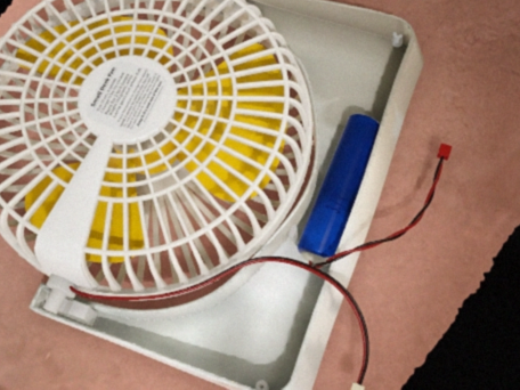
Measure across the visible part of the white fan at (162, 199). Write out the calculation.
Physical size ≈ 14.1 cm
Opposite edges: (4, 239), (308, 163)
Size in the image = √((308 - 4)² + (239 - 163)²) = 313 px
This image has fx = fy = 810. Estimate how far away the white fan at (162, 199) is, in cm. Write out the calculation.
Distance = focal length × physical size / size in the image = 810 × 14.1 / 313 = 36.5 cm
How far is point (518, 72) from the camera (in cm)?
42.8
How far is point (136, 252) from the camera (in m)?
0.341
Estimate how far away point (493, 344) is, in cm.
111.0
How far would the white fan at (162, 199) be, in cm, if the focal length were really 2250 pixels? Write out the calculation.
Distance = focal length × physical size / size in the image = 2250 × 14.1 / 313 = 101.4 cm
